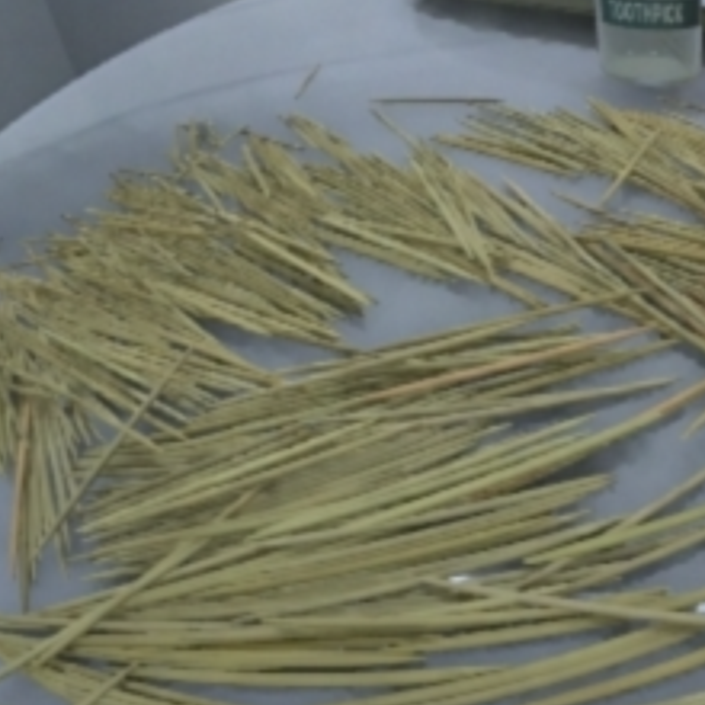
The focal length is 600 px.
Depth reading at the clear jar at (645,27)? [cm] Number only. -> 19.0
Depth reading at the surface at (49,277)? [cm] Number only. -> 19.4
Depth reading at the surface at (354,591)? [cm] Number only. -> 8.9
